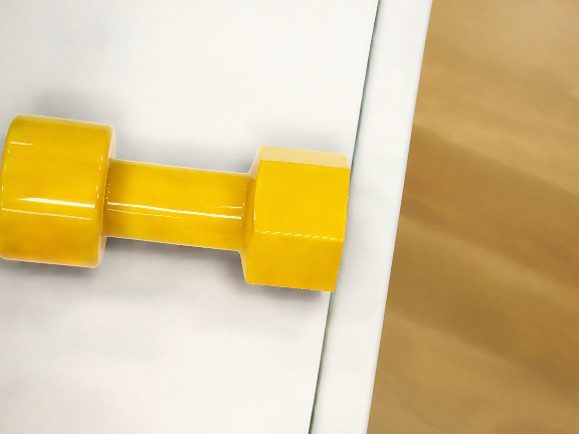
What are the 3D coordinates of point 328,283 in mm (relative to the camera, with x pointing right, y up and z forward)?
(8, -13, 303)

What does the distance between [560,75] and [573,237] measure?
0.049 meters

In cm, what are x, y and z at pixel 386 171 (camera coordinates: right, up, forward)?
(2.0, 1.0, 32.4)

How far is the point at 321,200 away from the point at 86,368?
60mm

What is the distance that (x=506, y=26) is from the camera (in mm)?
456

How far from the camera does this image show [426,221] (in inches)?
17.29

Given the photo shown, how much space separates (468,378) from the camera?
428 millimetres

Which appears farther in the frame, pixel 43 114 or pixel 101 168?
pixel 43 114

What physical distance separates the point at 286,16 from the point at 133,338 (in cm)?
7.7

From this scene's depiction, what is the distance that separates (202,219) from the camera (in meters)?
0.299

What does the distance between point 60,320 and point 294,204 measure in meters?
0.056

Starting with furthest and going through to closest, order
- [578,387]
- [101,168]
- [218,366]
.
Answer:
[578,387] → [218,366] → [101,168]

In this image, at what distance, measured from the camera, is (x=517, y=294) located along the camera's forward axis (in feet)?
1.428

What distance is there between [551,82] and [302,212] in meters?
0.178

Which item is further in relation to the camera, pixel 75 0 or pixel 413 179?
pixel 413 179

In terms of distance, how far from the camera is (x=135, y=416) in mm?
310

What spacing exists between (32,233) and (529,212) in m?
0.189

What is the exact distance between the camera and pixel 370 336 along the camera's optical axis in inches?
12.40

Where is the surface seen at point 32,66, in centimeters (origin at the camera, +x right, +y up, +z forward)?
(-5.5, 3.2, 32.7)

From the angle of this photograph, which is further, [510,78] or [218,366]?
[510,78]

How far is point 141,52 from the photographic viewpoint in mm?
329

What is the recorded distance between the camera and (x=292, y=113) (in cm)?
32.7

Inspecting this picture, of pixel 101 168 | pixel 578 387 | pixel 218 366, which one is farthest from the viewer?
pixel 578 387
